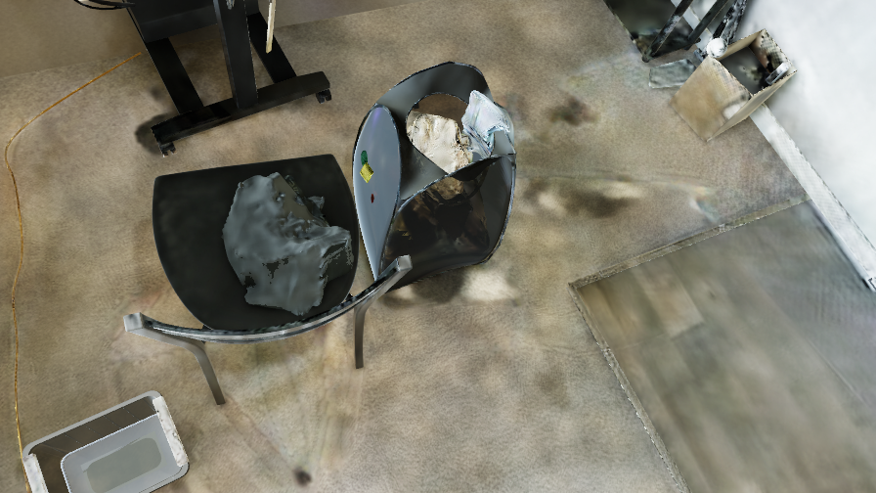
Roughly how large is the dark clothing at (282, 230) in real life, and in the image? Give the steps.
Physical size ≈ 33.6 cm
Edges: (258, 175), (315, 306)
Apparent size = √((315 − 258)² + (306 − 175)²) = 143 px
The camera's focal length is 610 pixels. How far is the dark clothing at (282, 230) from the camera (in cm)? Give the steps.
Distance = focal length × physical size / apparent size = 610 × 33.6 / 143 = 143.3 cm
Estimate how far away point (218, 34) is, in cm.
226.0
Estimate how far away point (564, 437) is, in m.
1.94
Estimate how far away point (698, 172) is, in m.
2.46
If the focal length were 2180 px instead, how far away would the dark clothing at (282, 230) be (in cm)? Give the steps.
Distance = focal length × physical size / apparent size = 2180 × 33.6 / 143 = 512.2 cm
